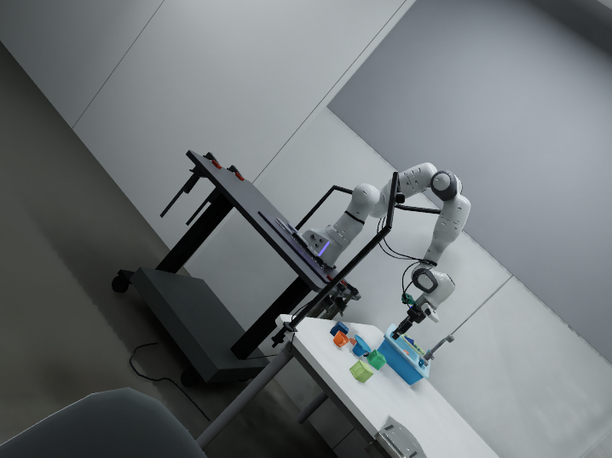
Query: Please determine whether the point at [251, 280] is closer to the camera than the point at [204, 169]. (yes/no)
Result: No
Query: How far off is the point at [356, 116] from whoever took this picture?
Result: 3.35 m
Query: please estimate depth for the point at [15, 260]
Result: 2.33 m
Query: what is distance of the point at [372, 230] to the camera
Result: 3.18 m
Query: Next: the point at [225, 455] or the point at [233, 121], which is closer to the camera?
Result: The point at [225, 455]
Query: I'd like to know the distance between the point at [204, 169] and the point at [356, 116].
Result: 1.17 m
